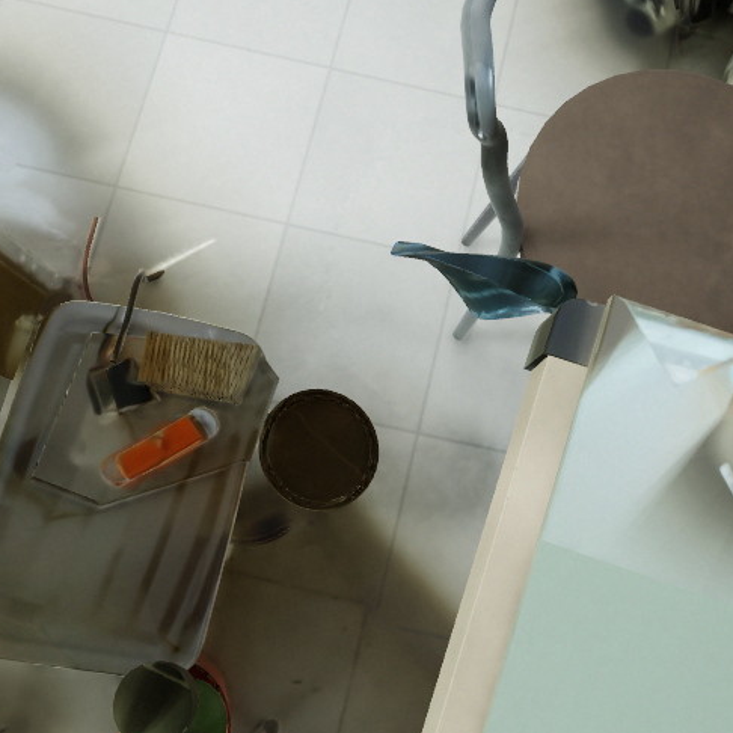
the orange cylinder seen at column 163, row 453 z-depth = 36.9 inches
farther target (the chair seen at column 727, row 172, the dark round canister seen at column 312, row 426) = the dark round canister
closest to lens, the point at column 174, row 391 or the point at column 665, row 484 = the point at column 665, row 484
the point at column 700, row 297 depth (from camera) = 30.9 inches
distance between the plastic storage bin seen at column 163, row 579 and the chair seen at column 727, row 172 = 33.0 inches
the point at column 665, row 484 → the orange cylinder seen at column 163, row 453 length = 26.8 inches
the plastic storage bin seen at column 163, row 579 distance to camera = 37.8 inches
